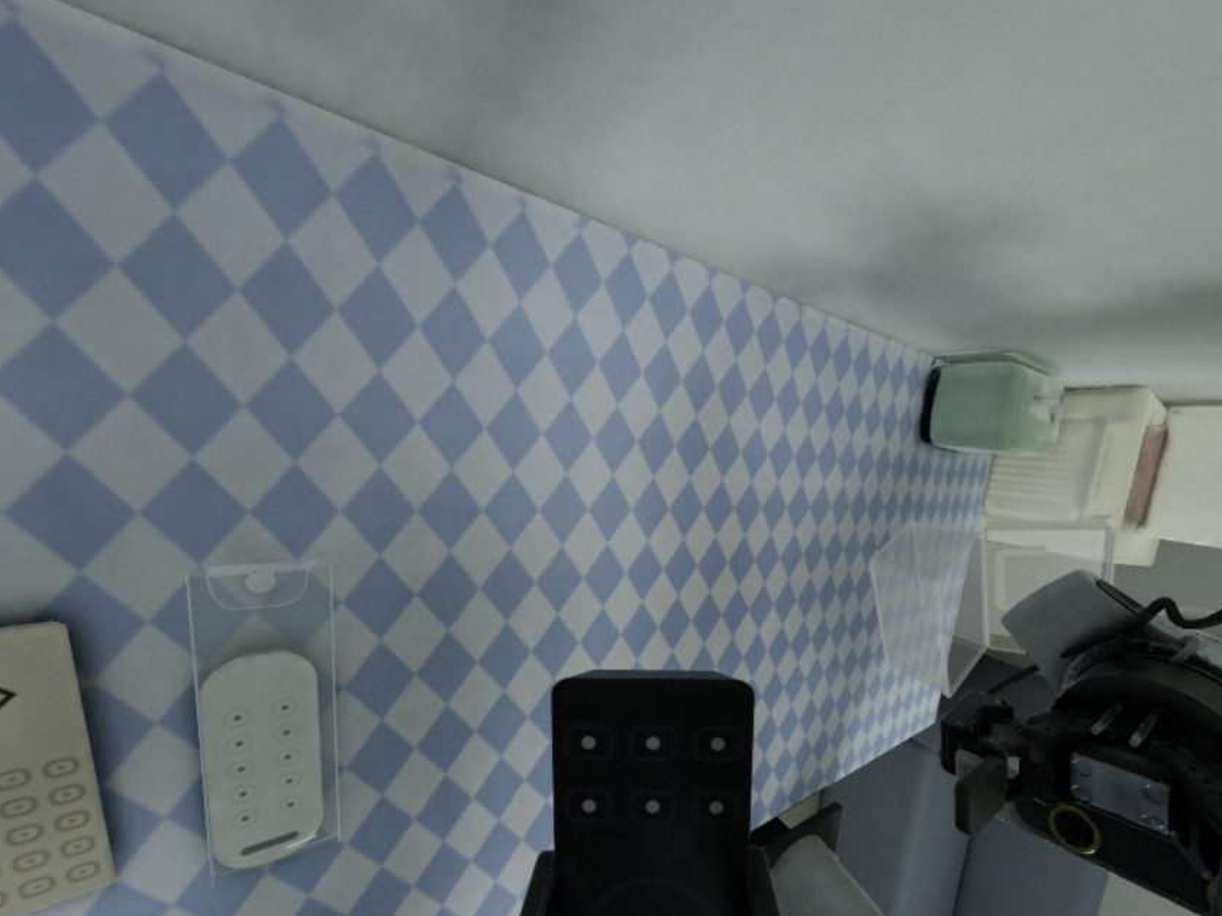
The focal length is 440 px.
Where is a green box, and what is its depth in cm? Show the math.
Position in the image: (947, 381)
Opposite edges: (955, 363), (961, 452)
Span in the image = √((961 − 955)² + (452 − 363)²) = 89 px
Physical span ≈ 11.7 cm
Distance from the camera = focal length × physical span ÷ span in the image = 440 × 11.7 ÷ 89 = 57.8 cm
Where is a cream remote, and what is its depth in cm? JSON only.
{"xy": [23, 818], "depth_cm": 19.5}
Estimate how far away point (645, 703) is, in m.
0.094
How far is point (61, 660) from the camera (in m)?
0.194
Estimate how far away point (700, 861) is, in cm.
9.8
